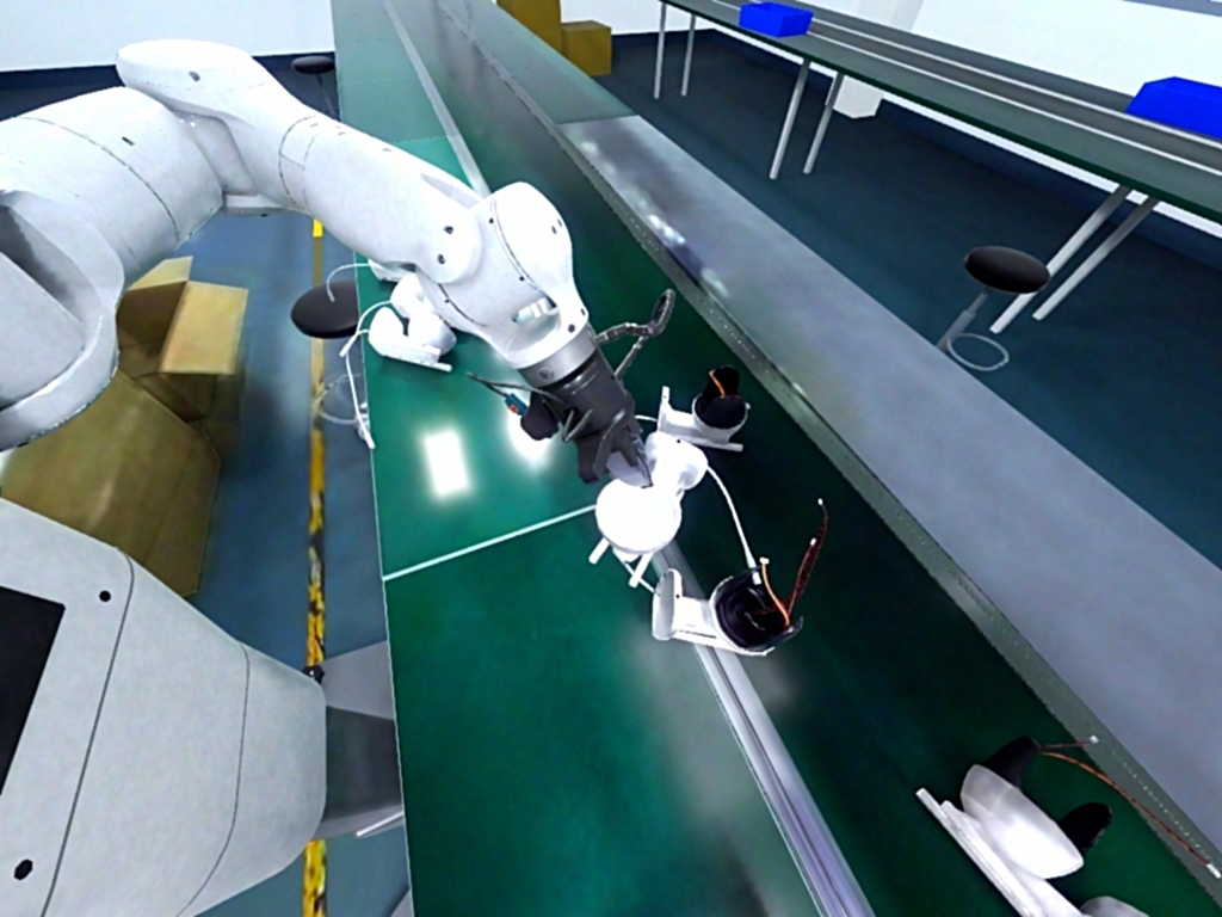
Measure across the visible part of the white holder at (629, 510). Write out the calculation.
Real span: about 14.8 cm
Edges: (614, 552), (681, 439)
Apparent span = sqrt((681 - 614)^2 + (552 - 439)^2) = 131 px
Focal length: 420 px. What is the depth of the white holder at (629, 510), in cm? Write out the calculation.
Distance = focal length * real span / apparent span = 420 * 14.8 / 131 = 47.5 cm
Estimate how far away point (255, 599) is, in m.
1.376
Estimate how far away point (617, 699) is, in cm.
50.8
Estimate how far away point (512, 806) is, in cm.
44.8
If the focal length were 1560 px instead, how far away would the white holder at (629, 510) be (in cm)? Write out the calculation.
Distance = focal length * real span / apparent span = 1560 * 14.8 / 131 = 176.2 cm
